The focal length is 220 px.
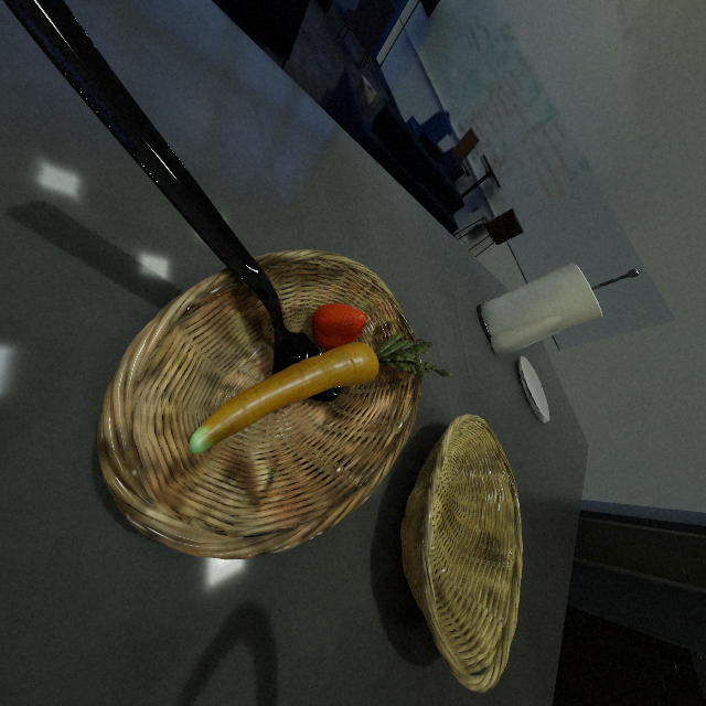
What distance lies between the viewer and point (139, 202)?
157 millimetres

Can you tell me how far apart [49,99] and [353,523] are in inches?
14.56

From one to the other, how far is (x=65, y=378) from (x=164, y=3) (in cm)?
41.8

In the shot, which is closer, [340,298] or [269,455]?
[269,455]

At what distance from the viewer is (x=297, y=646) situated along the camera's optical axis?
13.3 cm

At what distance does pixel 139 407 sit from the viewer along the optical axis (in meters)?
0.084

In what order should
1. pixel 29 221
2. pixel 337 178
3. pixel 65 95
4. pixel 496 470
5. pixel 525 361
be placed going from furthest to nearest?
1. pixel 525 361
2. pixel 337 178
3. pixel 496 470
4. pixel 65 95
5. pixel 29 221

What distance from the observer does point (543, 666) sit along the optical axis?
289 mm

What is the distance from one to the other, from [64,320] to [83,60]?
0.111 meters

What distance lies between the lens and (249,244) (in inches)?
8.12

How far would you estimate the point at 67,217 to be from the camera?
12.9 centimetres

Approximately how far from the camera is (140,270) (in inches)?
5.66

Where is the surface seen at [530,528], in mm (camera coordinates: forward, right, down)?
(401, 327, 325)

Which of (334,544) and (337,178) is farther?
(337,178)

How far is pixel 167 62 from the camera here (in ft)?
0.698

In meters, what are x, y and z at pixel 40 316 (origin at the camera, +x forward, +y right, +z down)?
(0.110, -0.159, -0.019)

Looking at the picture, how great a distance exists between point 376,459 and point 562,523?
698 mm
